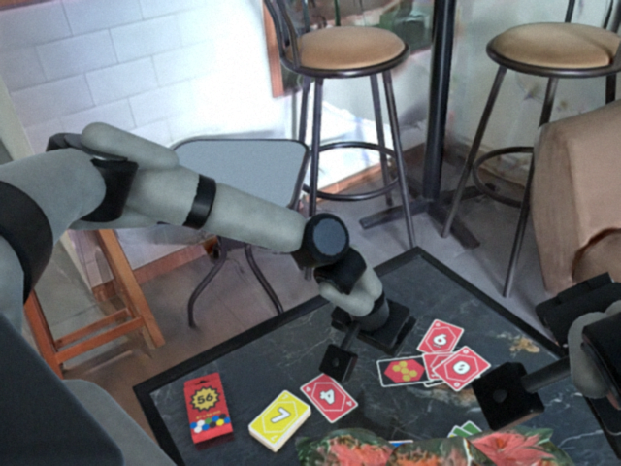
> i need the depth for the yellow card at pixel [278, 414]
From the viewpoint of this photo, the yellow card at pixel [278, 414] is 0.845 m away.
> Okay, the red cardboard card box at pixel [211, 423] versus pixel [76, 427]: which one's closer to the camera?
When the red cardboard card box at pixel [211, 423] and pixel [76, 427] are compared by distance to the camera, the closer is pixel [76, 427].
> What depth would a depth sensor at the camera report for pixel [114, 186]?
In camera coordinates, pixel [114, 186] has a depth of 0.535 m.
